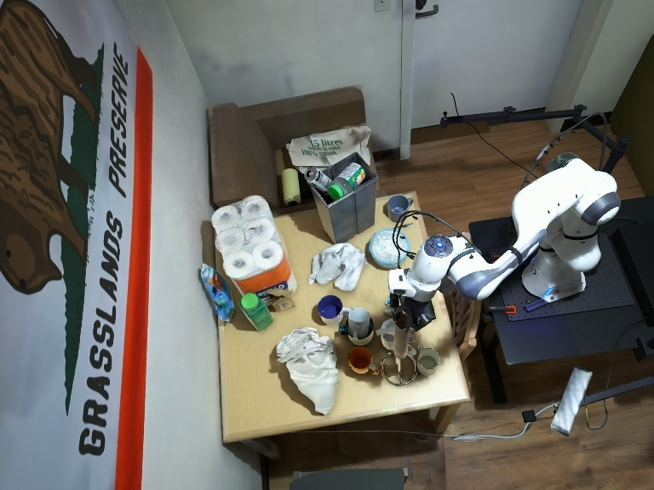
camera to the mug @ column 367, row 339 distance pls
Answer in a sentence. Answer: The camera's distance to the mug @ column 367, row 339 comes out to 1.97 metres.
How much farther into the scene does the green bottle @ column 257, row 317 lie than the brown cardboard tube @ column 399, row 333? Answer in a sentence. Answer: The green bottle @ column 257, row 317 sits deeper in the scene than the brown cardboard tube @ column 399, row 333, by 0.42 metres.
Determine whether the white cloth bag @ column 310, row 352 is located at a distance greater than 0.9 metres from the camera. Answer: Yes.
Seen from the camera, which is farther off, the spot at pixel column 54, row 79 or the silver-grey can @ column 317, row 178? Answer in a sentence. Answer: Measured from the camera, the farther of the spot at pixel column 54, row 79 and the silver-grey can @ column 317, row 178 is the silver-grey can @ column 317, row 178.
Which sits further from the lens, the spot at pixel column 209, row 456 or the spot at pixel column 381, row 114? Answer in a sentence. Answer: Ranking the spot at pixel column 381, row 114 and the spot at pixel column 209, row 456 by depth, the farther comes out as the spot at pixel column 381, row 114.
is the spot at pixel column 98, row 259 nearer to camera compared to the spot at pixel column 582, row 274 Answer: Yes.
